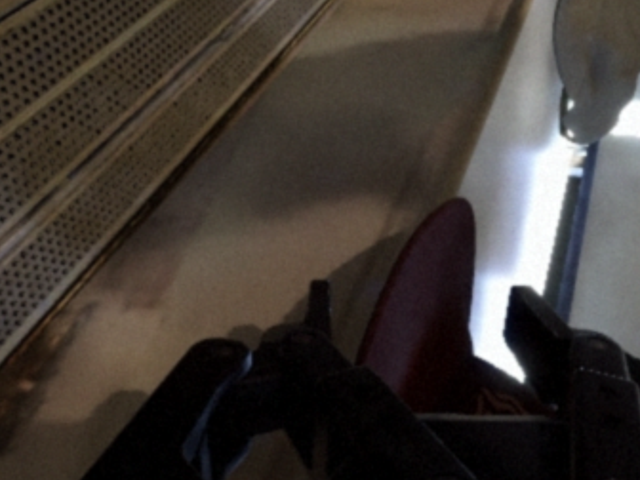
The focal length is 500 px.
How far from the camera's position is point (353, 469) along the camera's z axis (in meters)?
0.084

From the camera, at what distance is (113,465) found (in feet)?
0.274

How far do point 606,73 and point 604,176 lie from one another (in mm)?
291

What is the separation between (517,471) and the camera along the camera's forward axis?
8.2cm

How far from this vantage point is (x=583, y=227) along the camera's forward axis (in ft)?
2.233

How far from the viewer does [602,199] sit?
70.9cm

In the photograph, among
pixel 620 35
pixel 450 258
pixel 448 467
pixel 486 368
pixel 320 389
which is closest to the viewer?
pixel 448 467

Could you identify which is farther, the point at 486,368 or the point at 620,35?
the point at 620,35

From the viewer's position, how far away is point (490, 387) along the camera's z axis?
0.215 metres

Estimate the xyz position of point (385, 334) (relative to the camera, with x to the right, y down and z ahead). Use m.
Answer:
(0.020, 0.028, 0.144)

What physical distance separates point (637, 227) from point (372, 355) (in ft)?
2.226

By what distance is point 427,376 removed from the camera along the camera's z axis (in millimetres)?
189

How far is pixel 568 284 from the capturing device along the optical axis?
0.625m

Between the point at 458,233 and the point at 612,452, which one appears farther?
the point at 458,233

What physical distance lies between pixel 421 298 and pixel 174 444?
109mm

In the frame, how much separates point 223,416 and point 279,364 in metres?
0.017

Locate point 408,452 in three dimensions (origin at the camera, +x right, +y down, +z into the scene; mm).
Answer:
(15, 34, 79)
